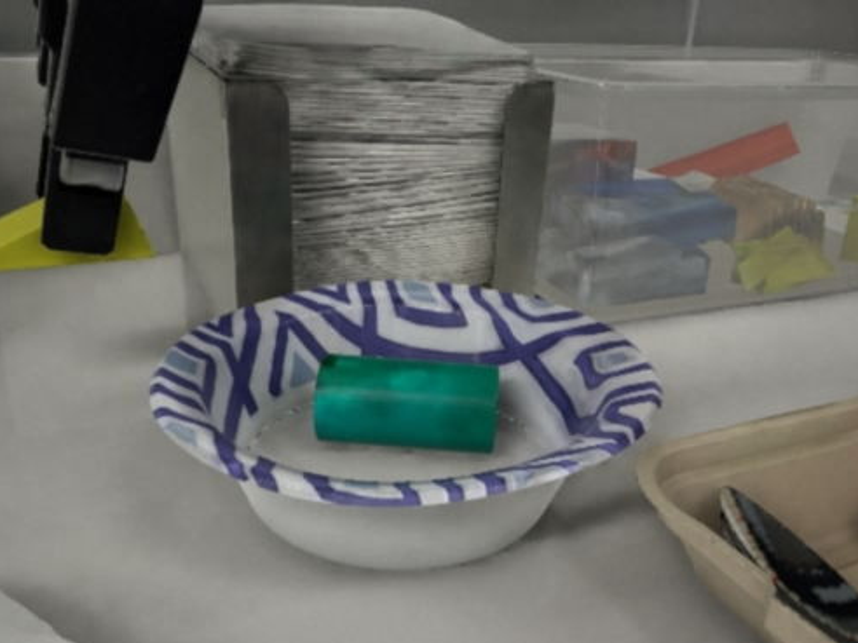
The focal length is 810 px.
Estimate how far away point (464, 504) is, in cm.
20.4
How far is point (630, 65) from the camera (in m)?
0.534
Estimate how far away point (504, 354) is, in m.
0.295
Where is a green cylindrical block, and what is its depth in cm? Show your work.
Pixel: (412, 419)
Opposite edges: (314, 396), (496, 410)
Span in pixels = sqrt((496 - 314)^2 + (410 - 396)^2) = 183 px
Actual span ≈ 5.9 cm
Depth = focal length * actual span / span in pixels = 810 * 5.9 / 183 = 26.1 cm
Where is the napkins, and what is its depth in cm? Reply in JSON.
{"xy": [335, 39], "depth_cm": 31.1}
